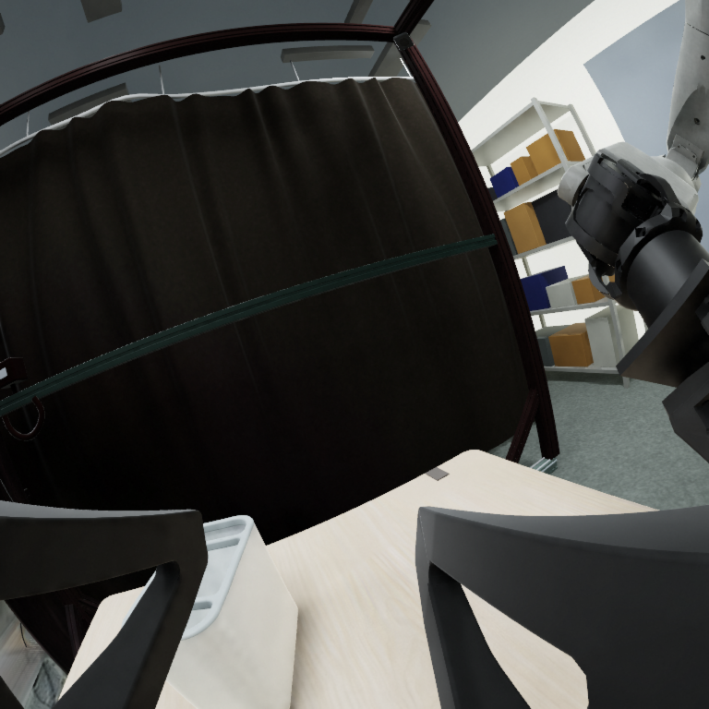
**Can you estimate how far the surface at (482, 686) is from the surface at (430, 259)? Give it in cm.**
Around 117.6 cm

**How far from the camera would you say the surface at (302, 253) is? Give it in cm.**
Around 141.3 cm

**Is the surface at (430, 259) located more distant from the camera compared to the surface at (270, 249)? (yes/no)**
No

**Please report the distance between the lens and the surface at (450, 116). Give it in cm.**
Around 119.1 cm

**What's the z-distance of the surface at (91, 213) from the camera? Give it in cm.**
Around 100.0 cm

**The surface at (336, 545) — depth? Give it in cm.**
Around 38.0 cm

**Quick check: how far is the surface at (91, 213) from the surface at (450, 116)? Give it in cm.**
Around 143.0 cm

